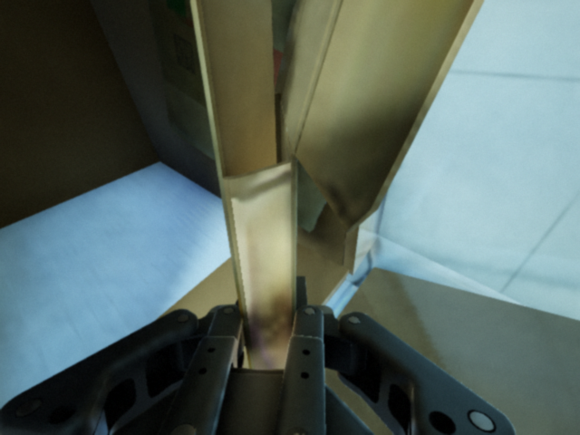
Measure how far the point at (441,178) and the point at (499,354) are from each other. Measure in centimeters. Digits only.
19.7
Is the point at (85,243) or is the point at (546,300) the farther one from the camera?
point at (85,243)
The point at (499,354) — depth? Measure in centimeters. Digits only.
24.7
How much distance separates the camera from the point at (455,286)? Measure in centimeters. Digits only.
36.6
Find the depth of the point at (441,178). Measure in centimeters. Digits only.
32.2
Give me the depth of the point at (516,223). Measure in centimeters. Digits only.
29.5
The point at (522,202) — depth? Measure in centimeters. Digits only.
28.0
